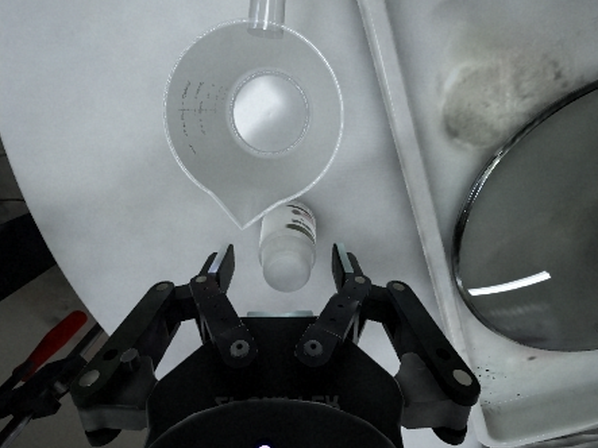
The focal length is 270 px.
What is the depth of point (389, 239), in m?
0.233
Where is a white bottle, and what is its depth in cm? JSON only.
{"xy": [292, 270], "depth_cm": 16.1}
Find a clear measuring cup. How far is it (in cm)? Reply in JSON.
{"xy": [205, 126], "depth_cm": 16.5}
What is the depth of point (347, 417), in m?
0.061
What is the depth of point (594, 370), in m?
0.272
